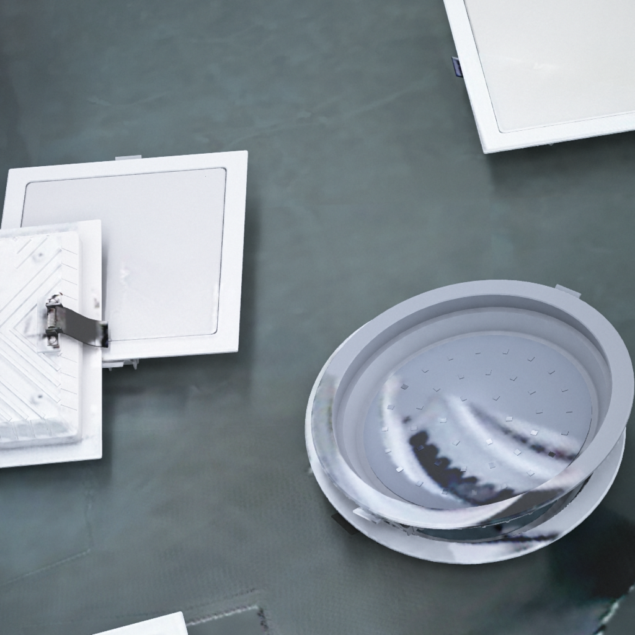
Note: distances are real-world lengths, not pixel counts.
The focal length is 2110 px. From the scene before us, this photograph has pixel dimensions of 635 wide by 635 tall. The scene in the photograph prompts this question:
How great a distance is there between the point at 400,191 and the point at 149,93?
0.182m

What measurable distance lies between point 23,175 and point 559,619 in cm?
42.3

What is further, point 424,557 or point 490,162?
point 490,162

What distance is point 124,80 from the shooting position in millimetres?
1354

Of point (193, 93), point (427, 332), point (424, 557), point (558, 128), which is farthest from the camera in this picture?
point (193, 93)

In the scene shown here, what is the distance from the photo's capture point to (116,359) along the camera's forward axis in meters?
1.183

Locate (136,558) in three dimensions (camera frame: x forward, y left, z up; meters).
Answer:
(1.145, 0.098, -0.131)

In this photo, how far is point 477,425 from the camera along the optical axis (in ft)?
3.699

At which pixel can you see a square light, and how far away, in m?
(188,345), 1.180 m

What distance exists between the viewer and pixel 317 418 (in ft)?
3.711

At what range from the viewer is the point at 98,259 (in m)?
1.205

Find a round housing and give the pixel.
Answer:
[425, 448]

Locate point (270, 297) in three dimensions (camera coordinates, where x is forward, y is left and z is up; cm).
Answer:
(124.3, 2.8, 1.2)

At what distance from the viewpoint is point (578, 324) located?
1.140 m

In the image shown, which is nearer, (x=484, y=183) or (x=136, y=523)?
(x=136, y=523)

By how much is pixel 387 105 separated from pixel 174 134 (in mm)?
135

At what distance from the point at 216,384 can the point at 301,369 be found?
4.9 centimetres

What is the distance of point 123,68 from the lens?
1360 mm

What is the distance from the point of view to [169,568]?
3.739 feet
